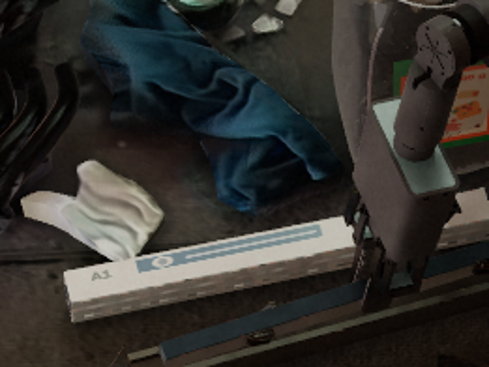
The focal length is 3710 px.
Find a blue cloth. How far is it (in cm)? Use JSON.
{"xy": [193, 87], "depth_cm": 323.8}
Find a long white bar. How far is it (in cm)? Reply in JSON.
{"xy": [96, 293], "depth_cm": 313.8}
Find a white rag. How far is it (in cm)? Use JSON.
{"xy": [128, 216], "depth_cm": 321.2}
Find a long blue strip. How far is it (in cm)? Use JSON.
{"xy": [227, 339], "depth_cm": 307.4}
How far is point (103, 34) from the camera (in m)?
3.287
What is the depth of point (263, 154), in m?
3.207
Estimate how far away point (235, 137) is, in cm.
322.8
